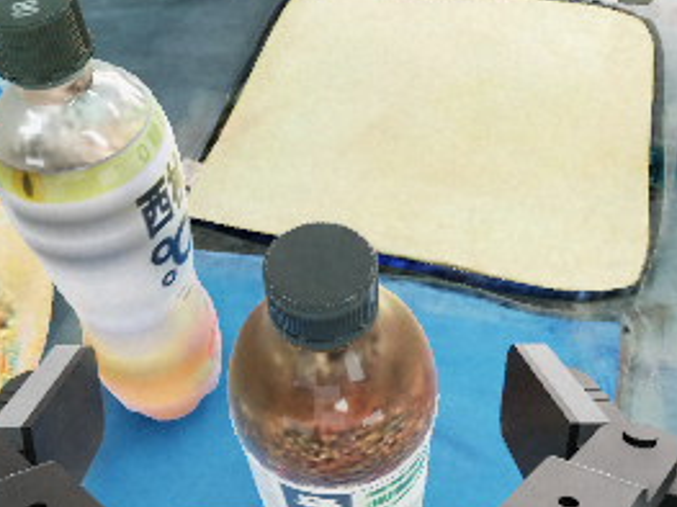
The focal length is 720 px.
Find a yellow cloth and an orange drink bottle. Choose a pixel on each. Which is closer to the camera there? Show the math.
Yellow cloth: at (397, 150), depth ≈ 47.5 cm
Orange drink bottle: at (52, 158), depth ≈ 22.9 cm
Comparison: 22.9 < 47.5
Answer: orange drink bottle
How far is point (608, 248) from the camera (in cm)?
41.8
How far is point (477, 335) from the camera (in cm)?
39.3
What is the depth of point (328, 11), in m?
0.565
